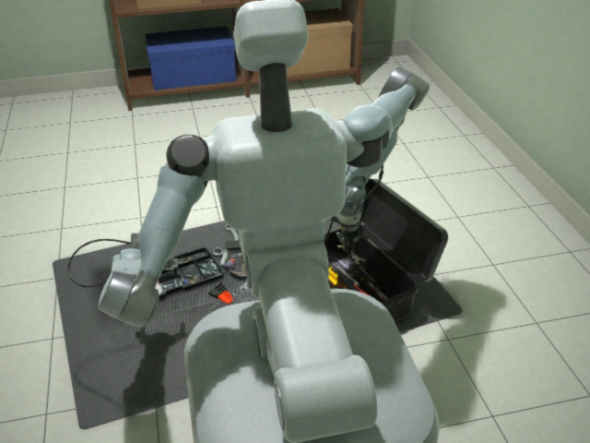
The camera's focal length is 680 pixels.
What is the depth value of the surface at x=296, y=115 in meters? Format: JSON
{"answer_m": 1.61}
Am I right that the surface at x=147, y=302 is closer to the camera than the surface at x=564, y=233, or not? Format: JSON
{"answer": true}
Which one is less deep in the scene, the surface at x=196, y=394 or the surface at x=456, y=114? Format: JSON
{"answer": "surface at x=196, y=394"}
